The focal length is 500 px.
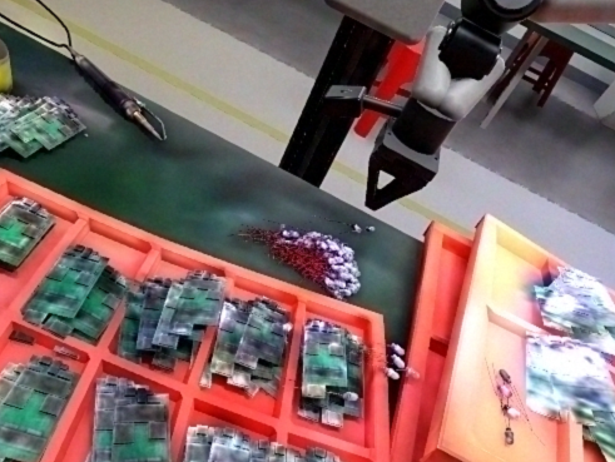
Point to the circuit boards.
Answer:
(570,373)

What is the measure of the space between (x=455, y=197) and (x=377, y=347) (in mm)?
1957

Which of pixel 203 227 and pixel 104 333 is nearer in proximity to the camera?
pixel 104 333

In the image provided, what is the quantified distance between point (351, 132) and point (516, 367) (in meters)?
2.019

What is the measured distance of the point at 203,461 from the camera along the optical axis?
359 millimetres

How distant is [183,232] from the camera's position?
529mm

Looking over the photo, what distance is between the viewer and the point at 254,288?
1.639 ft

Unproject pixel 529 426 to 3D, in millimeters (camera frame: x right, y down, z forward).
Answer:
(184, 162, 426)

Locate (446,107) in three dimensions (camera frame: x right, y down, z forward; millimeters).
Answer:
(140, -126, 497)

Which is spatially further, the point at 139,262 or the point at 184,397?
the point at 139,262

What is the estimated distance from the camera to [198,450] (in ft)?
1.194

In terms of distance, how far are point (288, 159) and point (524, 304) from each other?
1.969 feet

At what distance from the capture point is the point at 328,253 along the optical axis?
1.914ft

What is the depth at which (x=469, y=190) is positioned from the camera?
2.423 meters

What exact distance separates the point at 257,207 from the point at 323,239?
91mm

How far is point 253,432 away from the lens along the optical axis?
39.6cm

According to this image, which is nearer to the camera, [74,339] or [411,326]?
[74,339]

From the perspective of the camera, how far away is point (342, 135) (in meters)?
0.988
